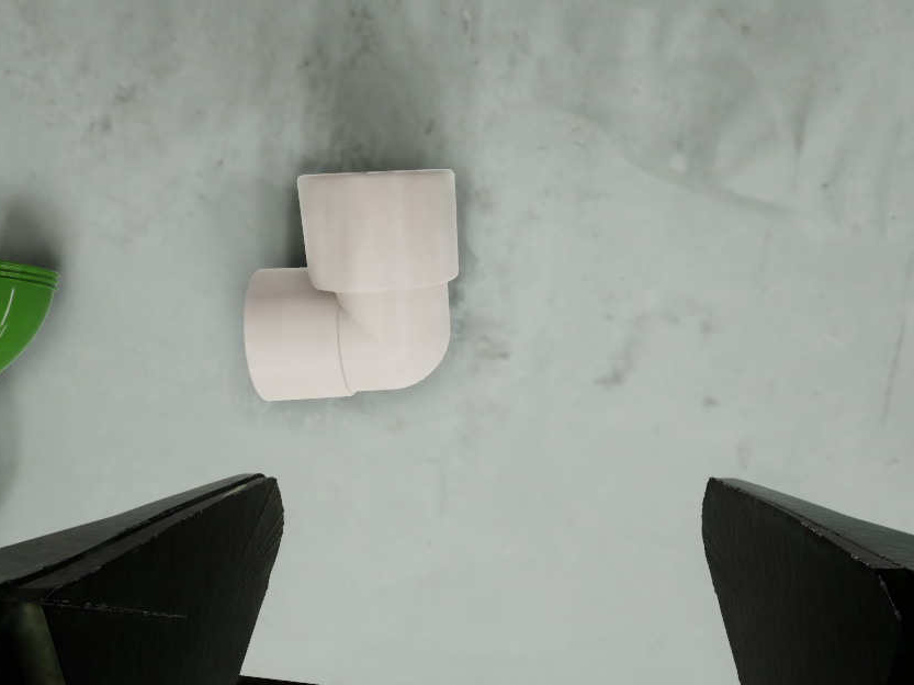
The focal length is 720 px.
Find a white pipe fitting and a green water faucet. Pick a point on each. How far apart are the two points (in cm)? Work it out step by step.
White pipe fitting: pixel (395, 256), depth ~ 15.7 cm
Green water faucet: pixel (11, 295), depth ~ 17.5 cm
Gap across the image ~ 9.7 cm
Depth gap = 17.5 - 15.7 = 1.8 cm
Straight-line distance = sqrt(gap across the image**2 + depth gap**2) = sqrt(9.7**2 + 1.8**2) = 9.9 cm
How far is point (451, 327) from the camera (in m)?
0.20
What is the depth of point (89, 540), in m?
0.08
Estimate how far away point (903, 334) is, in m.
0.20
